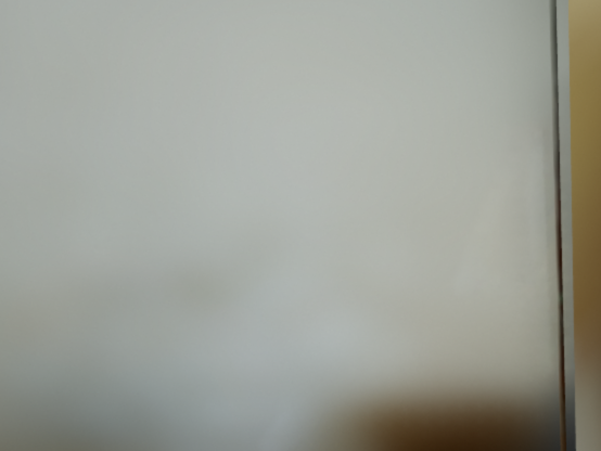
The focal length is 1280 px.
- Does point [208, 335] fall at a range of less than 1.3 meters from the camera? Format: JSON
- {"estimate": false}
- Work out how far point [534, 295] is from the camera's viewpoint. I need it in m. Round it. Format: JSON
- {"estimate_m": 3.0}
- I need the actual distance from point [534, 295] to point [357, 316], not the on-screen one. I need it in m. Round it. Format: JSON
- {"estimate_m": 0.4}
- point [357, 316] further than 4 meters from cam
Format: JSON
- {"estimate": false}
